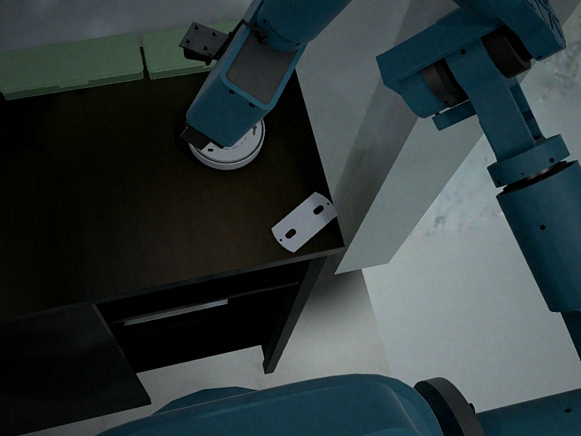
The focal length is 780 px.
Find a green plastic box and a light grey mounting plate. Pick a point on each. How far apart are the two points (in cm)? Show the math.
Green plastic box: pixel (113, 66), depth ≈ 102.8 cm
Light grey mounting plate: pixel (300, 216), depth ≈ 100.8 cm
Gap across the image ≈ 31.7 cm
Depth gap = 102.8 - 100.8 = 2.0 cm
Straight-line distance = √(gap across the image² + depth gap²) = √(31.7² + 2.0²) = 31.8 cm
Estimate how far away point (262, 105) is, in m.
0.56
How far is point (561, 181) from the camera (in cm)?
69.9
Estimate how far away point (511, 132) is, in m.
0.72
